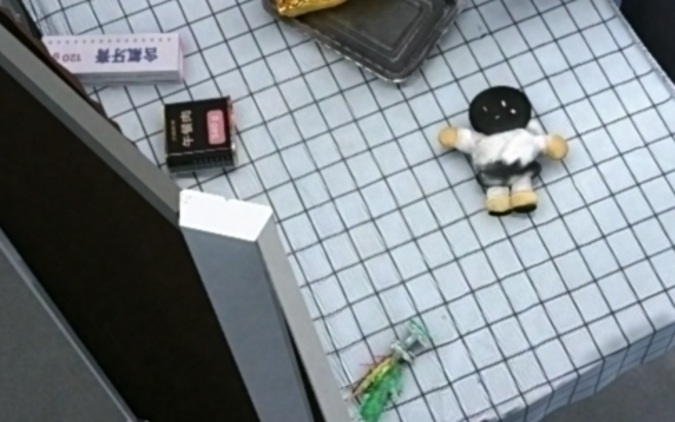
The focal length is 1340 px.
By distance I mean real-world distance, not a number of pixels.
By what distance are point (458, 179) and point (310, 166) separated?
193 millimetres

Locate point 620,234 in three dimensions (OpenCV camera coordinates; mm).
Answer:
(359, 30, 1691)

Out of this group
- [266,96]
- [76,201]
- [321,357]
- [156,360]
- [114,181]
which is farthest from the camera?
[266,96]

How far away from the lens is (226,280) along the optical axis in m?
0.679

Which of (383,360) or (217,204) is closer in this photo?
(217,204)

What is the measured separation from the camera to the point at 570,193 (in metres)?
1.714

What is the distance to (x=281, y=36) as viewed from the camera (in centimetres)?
181.5

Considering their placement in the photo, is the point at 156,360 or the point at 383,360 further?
the point at 383,360

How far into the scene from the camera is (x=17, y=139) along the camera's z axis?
980 mm

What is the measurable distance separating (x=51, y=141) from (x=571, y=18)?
1.064 meters

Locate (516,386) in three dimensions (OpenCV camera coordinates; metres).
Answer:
(0.216, 0.212, 1.624)

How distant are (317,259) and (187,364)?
0.401 meters

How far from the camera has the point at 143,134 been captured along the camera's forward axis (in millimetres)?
1767

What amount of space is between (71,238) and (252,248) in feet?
1.951

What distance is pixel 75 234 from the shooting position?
115.4 cm

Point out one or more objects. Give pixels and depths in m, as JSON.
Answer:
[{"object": "plush toy", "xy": [511, 145], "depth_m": 1.676}, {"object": "colourful feather shuttlecock", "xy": [382, 390], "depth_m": 1.616}, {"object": "black meat can", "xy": [208, 122], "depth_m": 1.718}]

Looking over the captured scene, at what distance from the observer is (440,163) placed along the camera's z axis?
5.691ft

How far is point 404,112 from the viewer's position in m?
1.765
